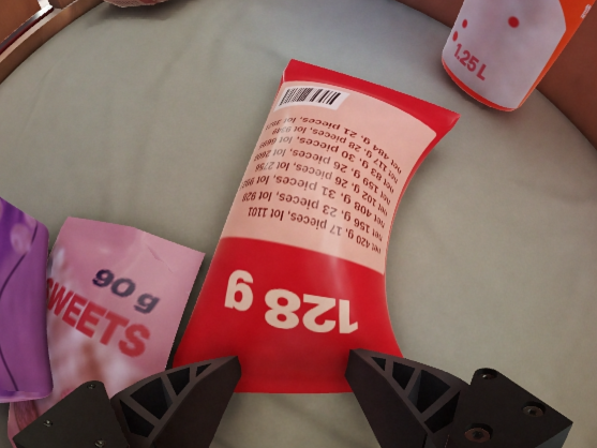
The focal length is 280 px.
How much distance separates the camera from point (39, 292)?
98 mm

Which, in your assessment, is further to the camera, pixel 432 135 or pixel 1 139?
pixel 1 139

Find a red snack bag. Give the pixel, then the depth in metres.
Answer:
(269,286), 0.100 metres

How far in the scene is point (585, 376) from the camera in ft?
0.342

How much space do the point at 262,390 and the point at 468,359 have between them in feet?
0.350

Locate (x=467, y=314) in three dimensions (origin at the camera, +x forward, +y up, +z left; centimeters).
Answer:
(12.7, -4.8, -9.1)

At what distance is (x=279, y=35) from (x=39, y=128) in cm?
24.7

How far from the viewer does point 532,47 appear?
0.121 metres

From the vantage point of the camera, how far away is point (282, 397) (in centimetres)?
11.2

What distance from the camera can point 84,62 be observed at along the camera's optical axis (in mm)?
217

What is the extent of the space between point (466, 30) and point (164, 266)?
0.847 ft

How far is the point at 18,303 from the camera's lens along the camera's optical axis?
8.1 centimetres

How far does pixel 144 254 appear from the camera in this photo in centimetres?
12.0

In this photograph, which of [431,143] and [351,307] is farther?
[431,143]

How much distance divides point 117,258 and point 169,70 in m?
0.170

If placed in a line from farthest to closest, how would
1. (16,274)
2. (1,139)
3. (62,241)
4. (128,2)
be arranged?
1. (128,2)
2. (1,139)
3. (62,241)
4. (16,274)

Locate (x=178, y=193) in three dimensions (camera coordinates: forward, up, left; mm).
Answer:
(151, 18, 69)

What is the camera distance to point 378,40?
0.219 metres
